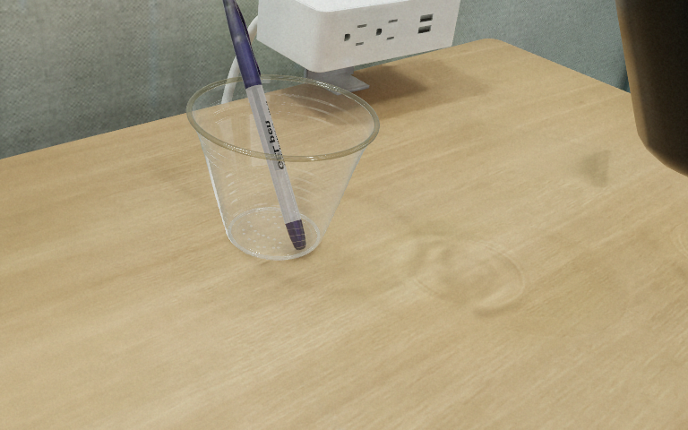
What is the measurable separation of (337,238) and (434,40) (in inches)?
8.87

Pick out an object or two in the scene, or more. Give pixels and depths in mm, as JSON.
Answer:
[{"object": "purple capped pen", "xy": [236, 26], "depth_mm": 420}]

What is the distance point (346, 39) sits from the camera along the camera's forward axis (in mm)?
540

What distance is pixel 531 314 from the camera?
40.3cm

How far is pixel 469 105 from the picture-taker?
0.624m

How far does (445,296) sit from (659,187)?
8.62 inches

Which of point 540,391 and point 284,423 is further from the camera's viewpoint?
point 540,391

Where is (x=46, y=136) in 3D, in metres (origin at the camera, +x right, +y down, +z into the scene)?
(-0.221, -0.058, 0.590)

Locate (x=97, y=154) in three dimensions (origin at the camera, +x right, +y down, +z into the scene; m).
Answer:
(-0.153, -0.037, 0.491)

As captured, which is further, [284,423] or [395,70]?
[395,70]

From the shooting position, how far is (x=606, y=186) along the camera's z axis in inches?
20.98

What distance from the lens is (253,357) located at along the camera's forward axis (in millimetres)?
353

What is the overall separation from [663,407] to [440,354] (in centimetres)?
10.2

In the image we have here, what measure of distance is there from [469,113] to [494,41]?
0.183 m

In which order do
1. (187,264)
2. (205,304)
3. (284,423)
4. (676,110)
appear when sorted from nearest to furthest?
(676,110) → (284,423) → (205,304) → (187,264)

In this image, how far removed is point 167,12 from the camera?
24.32 inches

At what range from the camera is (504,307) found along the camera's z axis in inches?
15.98

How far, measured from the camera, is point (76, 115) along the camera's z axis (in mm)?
600
